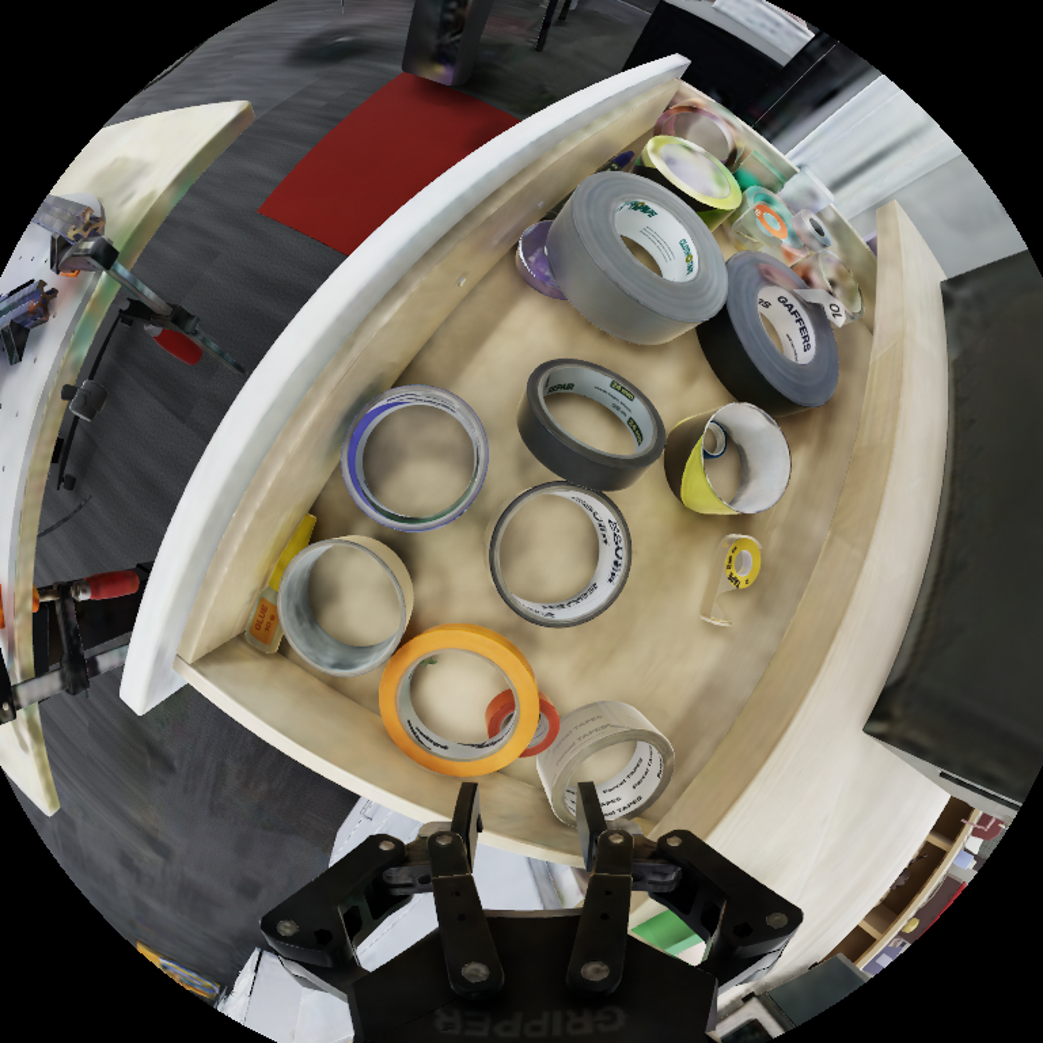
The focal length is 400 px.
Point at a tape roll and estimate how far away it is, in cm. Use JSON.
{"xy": [355, 431], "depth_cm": 20.8}
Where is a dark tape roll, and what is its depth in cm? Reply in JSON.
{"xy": [774, 372], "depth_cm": 26.1}
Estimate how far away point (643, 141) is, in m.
0.292
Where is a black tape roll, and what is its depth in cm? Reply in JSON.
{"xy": [615, 572], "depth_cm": 24.3}
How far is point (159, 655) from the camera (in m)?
0.138
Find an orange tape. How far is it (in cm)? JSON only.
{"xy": [409, 723], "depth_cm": 23.6}
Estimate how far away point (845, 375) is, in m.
0.344
